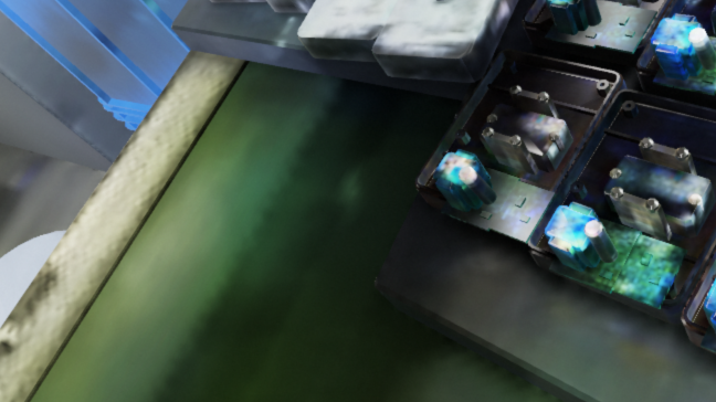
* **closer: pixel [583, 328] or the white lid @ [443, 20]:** pixel [583, 328]
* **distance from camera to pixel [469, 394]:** 15.2 inches
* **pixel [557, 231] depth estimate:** 12.7 inches
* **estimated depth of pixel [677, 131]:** 14.0 inches
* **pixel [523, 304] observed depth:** 14.2 inches
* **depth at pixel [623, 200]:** 12.7 inches
